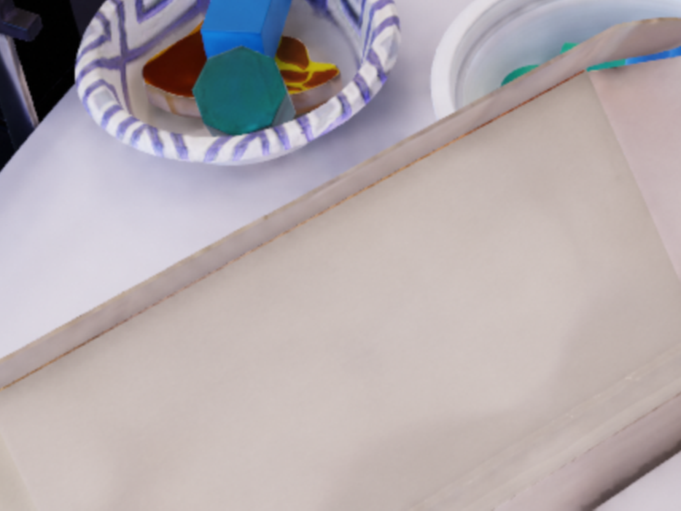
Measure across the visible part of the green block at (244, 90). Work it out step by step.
Real span ≈ 3.9 cm
Edges: (198, 108), (281, 77)
Span in pixels = √((281 − 198)² + (108 − 77)²) = 89 px
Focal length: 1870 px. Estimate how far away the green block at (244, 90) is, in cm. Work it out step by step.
Distance = focal length × real span ÷ span in pixels = 1870 × 3.9 ÷ 89 = 81.9 cm
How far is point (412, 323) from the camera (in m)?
0.651
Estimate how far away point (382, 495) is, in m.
0.646
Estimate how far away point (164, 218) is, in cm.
83.9
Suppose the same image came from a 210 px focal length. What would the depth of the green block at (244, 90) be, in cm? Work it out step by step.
Distance = focal length × real span ÷ span in pixels = 210 × 3.9 ÷ 89 = 9.2 cm
